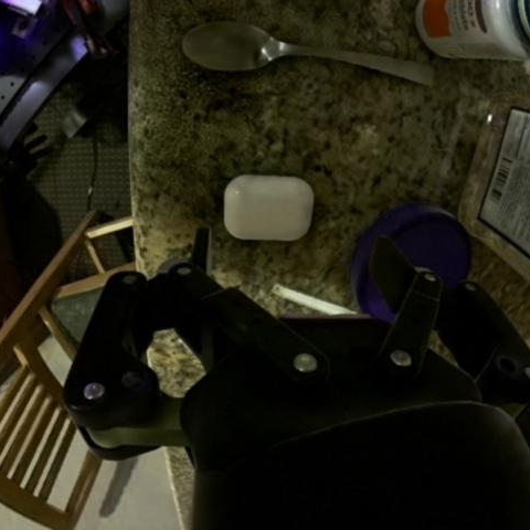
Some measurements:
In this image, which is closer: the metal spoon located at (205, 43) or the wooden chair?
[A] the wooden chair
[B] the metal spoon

[B]

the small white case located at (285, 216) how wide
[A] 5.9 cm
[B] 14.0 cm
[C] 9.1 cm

[A]

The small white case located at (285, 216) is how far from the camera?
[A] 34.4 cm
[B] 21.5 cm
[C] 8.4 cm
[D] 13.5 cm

[B]

